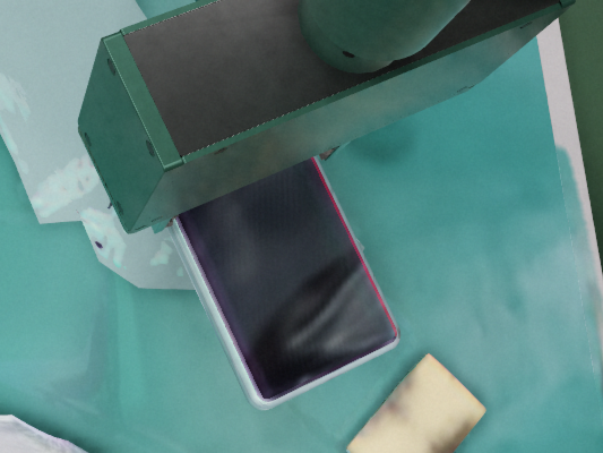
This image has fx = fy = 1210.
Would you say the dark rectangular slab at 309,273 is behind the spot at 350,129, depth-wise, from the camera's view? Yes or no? Yes.
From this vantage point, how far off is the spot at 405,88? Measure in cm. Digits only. 40.1
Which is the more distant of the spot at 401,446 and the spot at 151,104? spot at 401,446
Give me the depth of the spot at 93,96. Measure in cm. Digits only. 38.6
